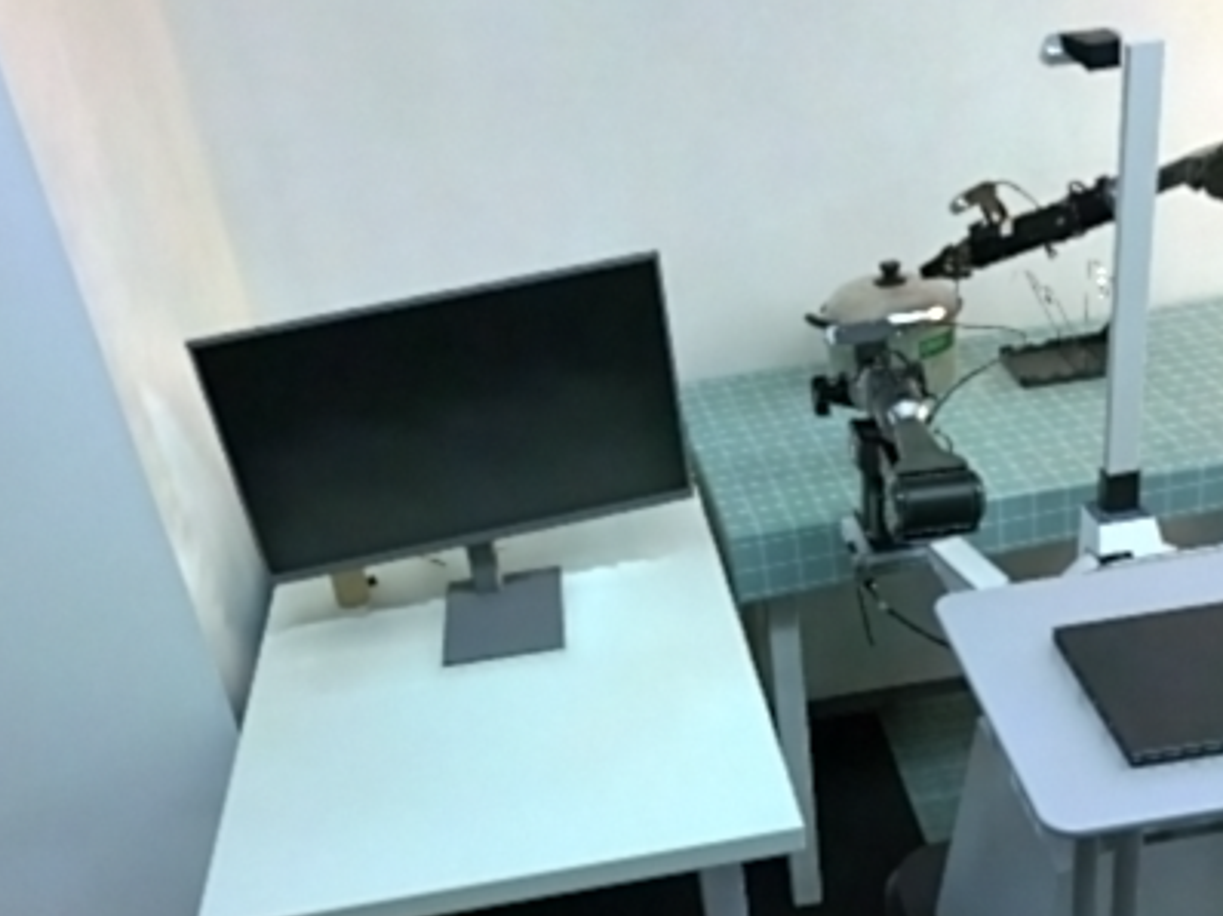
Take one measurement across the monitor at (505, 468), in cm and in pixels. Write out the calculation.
Physical size ≈ 53.8 cm
Edge pixels: (246, 519), (685, 434)
Apparent size = sqrt((685 - 246)^2 + (519 - 434)^2) = 447 px
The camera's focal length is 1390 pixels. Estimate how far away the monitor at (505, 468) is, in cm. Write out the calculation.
Distance from the camera = focal length * physical size / apparent size = 1390 * 53.8 / 447 = 167.3 cm
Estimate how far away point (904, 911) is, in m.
2.041
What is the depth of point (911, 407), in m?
1.585
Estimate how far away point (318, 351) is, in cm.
156.6
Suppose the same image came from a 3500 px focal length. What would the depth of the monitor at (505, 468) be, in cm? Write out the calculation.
Distance from the camera = focal length * physical size / apparent size = 3500 * 53.8 / 447 = 421.3 cm
